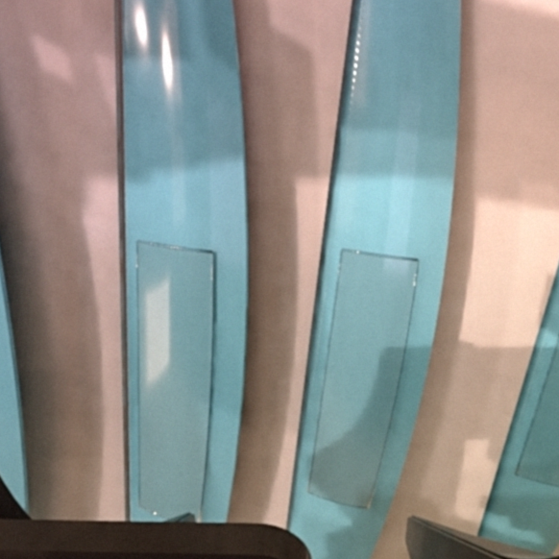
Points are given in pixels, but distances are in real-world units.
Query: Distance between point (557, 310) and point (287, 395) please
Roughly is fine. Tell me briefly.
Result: ~5 in
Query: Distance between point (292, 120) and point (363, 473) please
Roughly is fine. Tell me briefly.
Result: ~6 in
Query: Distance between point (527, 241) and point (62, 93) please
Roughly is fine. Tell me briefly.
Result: ~8 in
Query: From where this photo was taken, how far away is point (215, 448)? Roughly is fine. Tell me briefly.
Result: It's about 7 in away.
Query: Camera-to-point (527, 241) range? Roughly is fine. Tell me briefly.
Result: 8 in.
